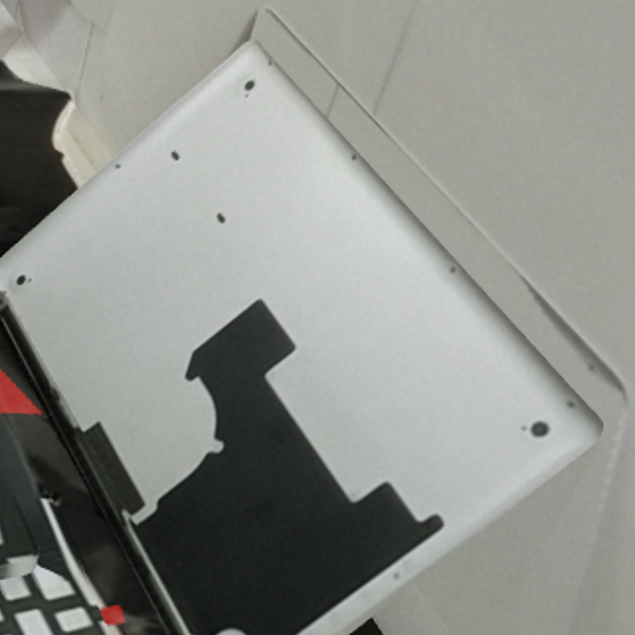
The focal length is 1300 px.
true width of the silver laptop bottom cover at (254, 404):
0.224 m
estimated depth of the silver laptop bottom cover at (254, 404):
0.673 m
